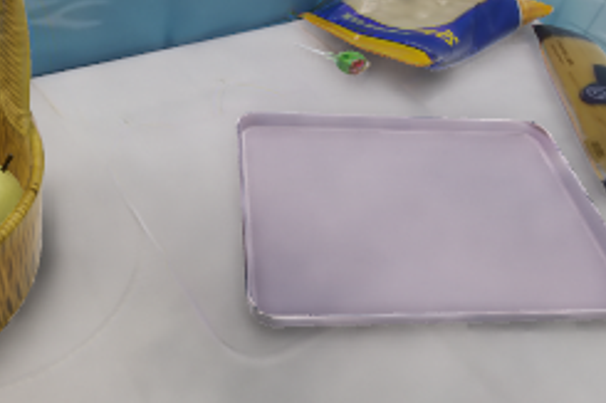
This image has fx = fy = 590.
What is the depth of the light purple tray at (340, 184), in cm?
49.2
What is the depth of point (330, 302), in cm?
41.0
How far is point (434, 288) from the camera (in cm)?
43.0
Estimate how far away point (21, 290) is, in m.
0.37
